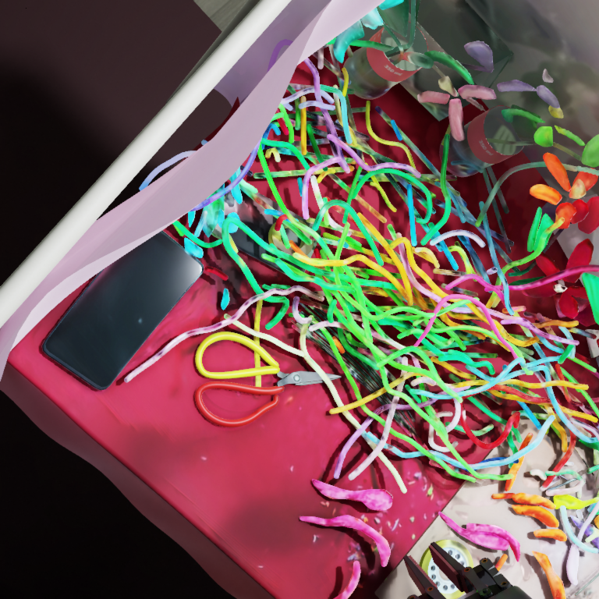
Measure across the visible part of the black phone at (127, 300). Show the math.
Actual size ≈ 16.4 cm
Opposite edges: (69, 371), (176, 241)
Size in the image = √((176 − 69)² + (371 − 241)²) = 168 px
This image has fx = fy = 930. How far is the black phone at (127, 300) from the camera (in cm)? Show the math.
Distance = focal length × actual size ÷ size in the image = 930 × 16.4 ÷ 168 = 90.8 cm
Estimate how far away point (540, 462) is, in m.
1.122
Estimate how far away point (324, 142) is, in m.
1.018
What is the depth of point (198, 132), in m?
1.744
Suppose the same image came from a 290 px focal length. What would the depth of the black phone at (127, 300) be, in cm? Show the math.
Distance = focal length × actual size ÷ size in the image = 290 × 16.4 ÷ 168 = 28.3 cm
